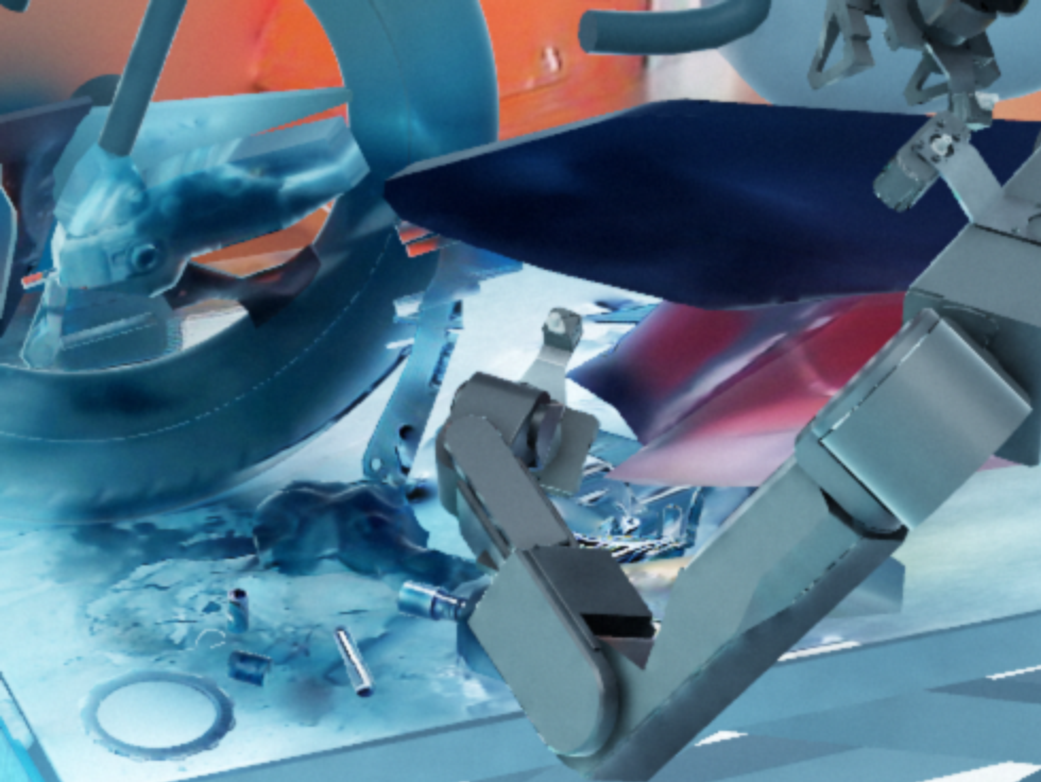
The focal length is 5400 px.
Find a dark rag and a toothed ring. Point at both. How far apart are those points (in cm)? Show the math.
Dark rag: at (317, 545), depth ≈ 435.8 cm
Toothed ring: at (83, 708), depth ≈ 418.0 cm
Difference in the image plane ≈ 20.9 cm
Depth difference = 435.8 − 418.0 = 17.8 cm
Distance = √(difference in the image plane² + depth difference²) = √(20.9² + 17.8²) = 27.5 cm
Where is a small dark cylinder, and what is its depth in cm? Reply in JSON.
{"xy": [245, 672], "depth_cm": 421.1}
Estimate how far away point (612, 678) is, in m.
3.948
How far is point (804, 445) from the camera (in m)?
3.794
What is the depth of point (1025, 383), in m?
3.825
